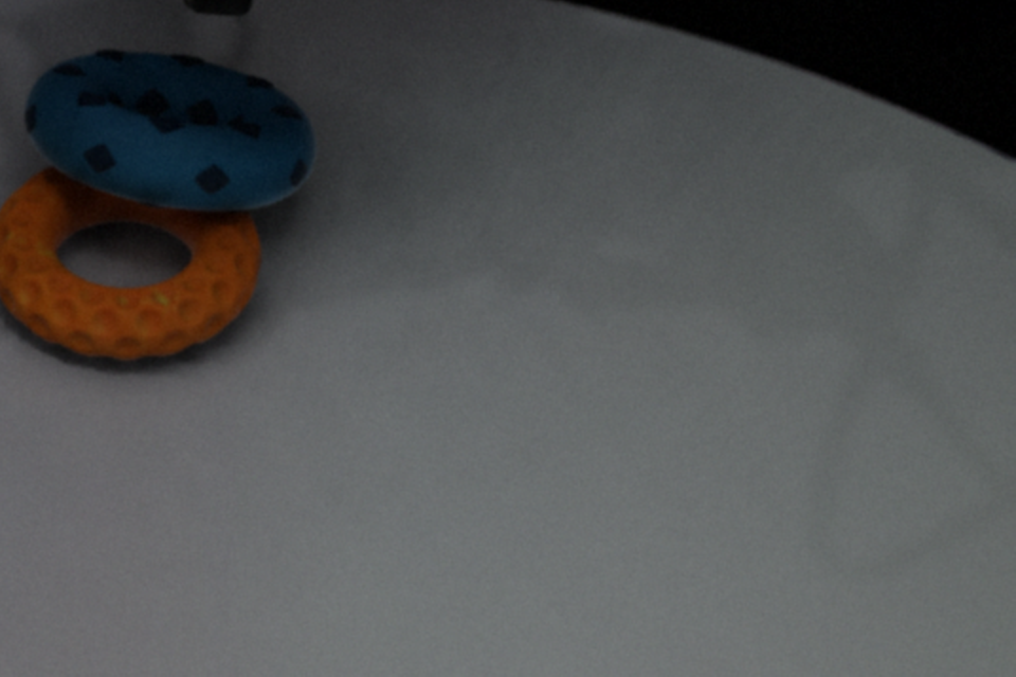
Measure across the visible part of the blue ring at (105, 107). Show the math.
Physical span ~ 9.6 cm
Opposite edges: (24, 120), (316, 143)
Apparent span = sqrt((316 - 24)**2 + (143 - 120)**2) = 293 px
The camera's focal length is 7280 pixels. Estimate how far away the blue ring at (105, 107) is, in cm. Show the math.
Depth = focal length * physical span / apparent span = 7280 * 9.6 / 293 = 238.5 cm
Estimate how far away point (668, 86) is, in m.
2.458
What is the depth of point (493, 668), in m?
2.254
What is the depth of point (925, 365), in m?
2.358
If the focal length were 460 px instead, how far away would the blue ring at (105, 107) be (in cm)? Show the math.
Depth = focal length * physical span / apparent span = 460 * 9.6 / 293 = 15.1 cm
